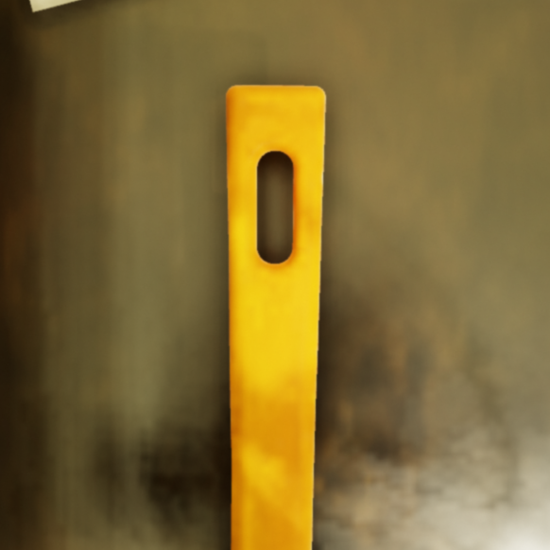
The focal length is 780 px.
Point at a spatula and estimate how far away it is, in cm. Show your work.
Location: (275, 324)
Opposite edges: (231, 441), (314, 442)
Size in the image = √((314 − 231)² + (442 − 441)²) = 83 px
True size ≈ 2.0 cm
Distance = focal length × true size / size in the image = 780 × 2.0 / 83 = 18.8 cm
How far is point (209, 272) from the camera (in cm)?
21.0
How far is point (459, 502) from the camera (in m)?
0.217
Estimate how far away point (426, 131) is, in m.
0.207
